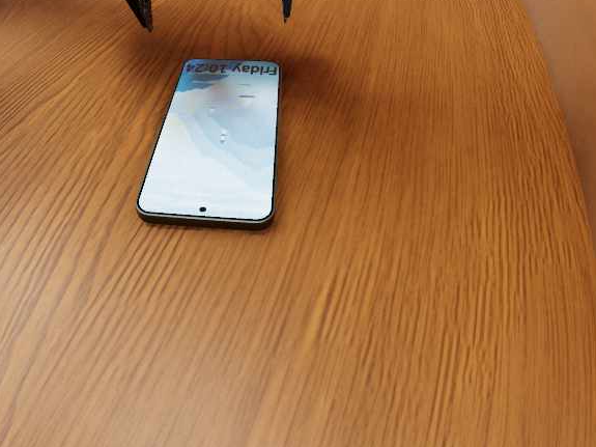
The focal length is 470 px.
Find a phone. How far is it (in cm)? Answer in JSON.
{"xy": [200, 176], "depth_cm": 26.3}
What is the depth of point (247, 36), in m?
0.40
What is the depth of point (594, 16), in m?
0.28
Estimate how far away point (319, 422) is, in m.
0.17
